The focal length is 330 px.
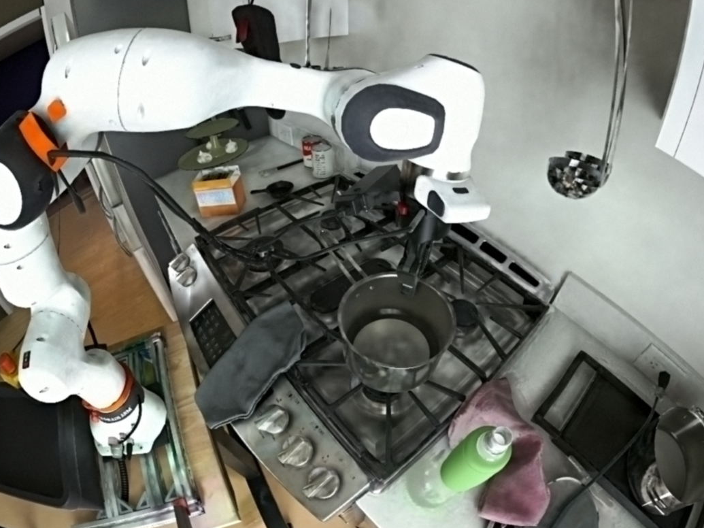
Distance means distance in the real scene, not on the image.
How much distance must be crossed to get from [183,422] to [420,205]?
71.3 cm

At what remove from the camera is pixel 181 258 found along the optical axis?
2.637 feet

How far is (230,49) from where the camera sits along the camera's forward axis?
0.947 ft

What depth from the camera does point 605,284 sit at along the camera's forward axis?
1.933 ft

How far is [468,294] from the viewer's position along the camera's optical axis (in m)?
0.79

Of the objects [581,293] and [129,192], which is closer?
[581,293]

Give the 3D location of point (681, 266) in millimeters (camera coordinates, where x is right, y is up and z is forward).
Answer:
(636, 9, 418)

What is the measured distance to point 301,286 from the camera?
0.82m

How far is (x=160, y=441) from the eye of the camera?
58.4 centimetres

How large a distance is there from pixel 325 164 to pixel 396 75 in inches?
33.41

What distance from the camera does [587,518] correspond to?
0.33m

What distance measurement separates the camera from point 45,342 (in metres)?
0.34

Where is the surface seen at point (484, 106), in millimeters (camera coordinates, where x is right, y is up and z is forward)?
(297, 362, 658)

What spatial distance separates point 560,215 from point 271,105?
0.62 meters

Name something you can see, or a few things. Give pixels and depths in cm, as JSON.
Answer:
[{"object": "steel pot", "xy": [401, 343], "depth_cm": 54.2}, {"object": "green bottle", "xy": [494, 444], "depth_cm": 31.1}, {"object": "gray towel", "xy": [237, 386], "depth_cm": 56.9}, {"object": "steel pan", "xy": [672, 454], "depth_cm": 36.5}]

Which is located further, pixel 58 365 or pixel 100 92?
pixel 58 365

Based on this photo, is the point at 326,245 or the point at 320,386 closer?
the point at 326,245

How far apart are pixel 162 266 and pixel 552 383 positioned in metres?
1.70
